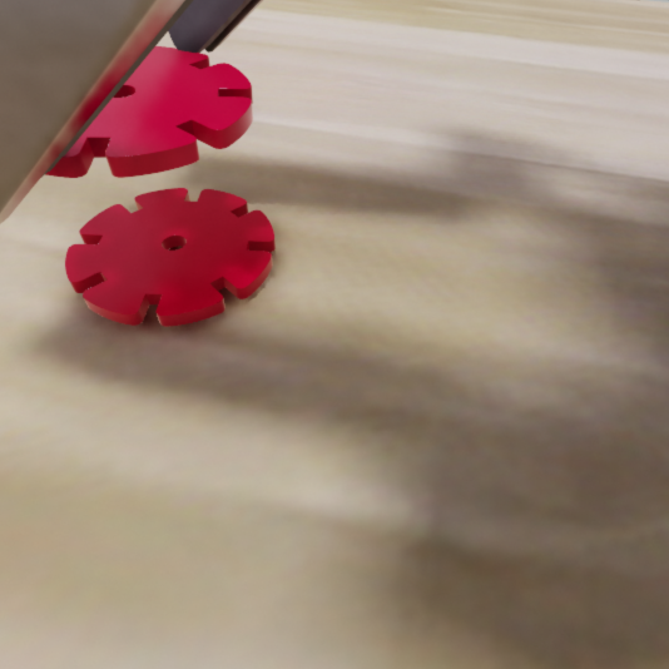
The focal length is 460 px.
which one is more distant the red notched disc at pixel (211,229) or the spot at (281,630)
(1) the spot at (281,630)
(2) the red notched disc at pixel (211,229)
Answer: (2)
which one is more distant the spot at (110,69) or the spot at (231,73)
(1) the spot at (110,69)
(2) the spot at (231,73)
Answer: (2)
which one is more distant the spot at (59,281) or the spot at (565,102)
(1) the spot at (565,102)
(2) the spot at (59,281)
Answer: (1)
